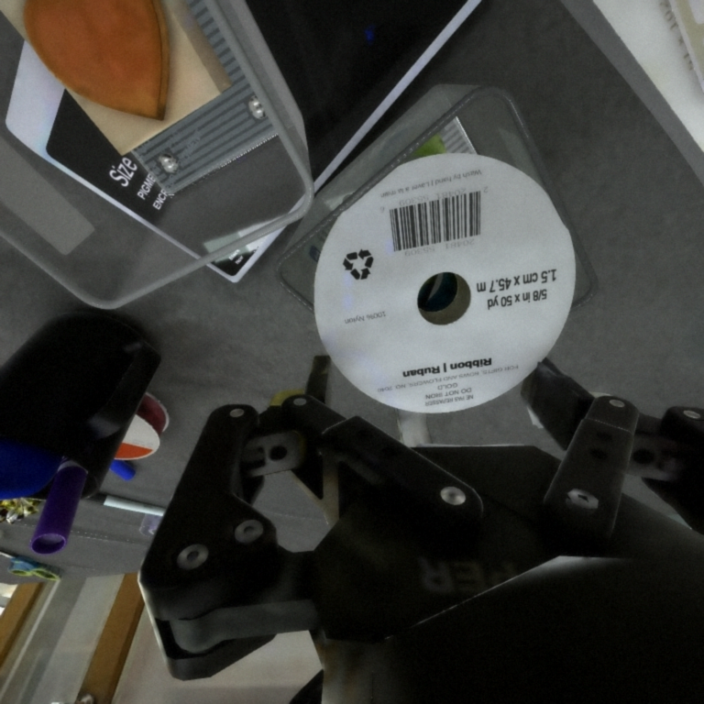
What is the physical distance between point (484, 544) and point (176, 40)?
17.4cm

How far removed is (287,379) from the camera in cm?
31.2

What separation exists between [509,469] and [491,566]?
0.095ft

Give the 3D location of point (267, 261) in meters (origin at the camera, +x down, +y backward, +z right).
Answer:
(-0.057, -0.231, -0.054)

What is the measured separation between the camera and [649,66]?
0.159 m

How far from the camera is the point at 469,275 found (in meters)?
0.136

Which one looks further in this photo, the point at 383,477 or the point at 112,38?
the point at 112,38

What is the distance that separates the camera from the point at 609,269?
0.233 metres

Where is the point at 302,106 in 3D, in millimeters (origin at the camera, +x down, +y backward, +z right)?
(-106, -157, -21)

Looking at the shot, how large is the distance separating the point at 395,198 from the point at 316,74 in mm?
71

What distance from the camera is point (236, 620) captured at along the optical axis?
2.64 inches

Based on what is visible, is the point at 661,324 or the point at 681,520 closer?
the point at 661,324

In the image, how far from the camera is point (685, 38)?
0.150 m

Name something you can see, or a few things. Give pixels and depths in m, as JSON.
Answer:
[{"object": "black cup", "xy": [92, 409], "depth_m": 0.216}, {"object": "white disc", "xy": [401, 340], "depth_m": 0.144}]

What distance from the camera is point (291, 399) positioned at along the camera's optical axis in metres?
0.115

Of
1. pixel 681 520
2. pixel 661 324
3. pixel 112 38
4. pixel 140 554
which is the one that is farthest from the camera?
pixel 681 520

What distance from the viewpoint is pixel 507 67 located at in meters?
0.161
